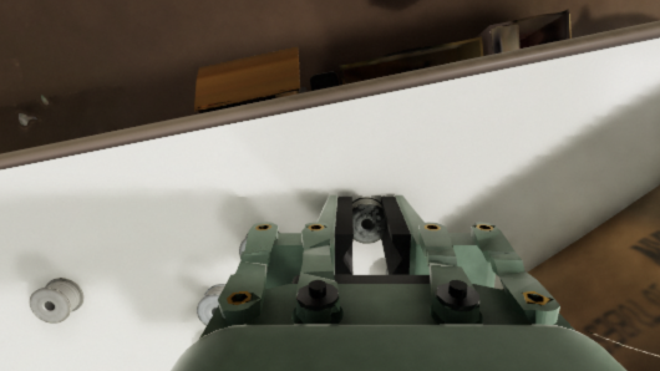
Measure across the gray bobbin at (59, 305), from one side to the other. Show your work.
Physical span: about 2.1 cm
Edges: (44, 286), (69, 316)
Span in pixels = sqrt((69 - 44)^2 + (316 - 286)^2) = 39 px
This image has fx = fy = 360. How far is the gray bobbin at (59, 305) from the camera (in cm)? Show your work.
Depth = focal length * physical span / span in pixels = 360 * 2.1 / 39 = 19.4 cm
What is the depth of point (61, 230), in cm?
19.7
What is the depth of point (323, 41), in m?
0.99
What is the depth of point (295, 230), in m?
0.20
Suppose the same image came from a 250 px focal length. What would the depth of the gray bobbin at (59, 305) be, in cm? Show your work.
Depth = focal length * physical span / span in pixels = 250 * 2.1 / 39 = 13.5 cm
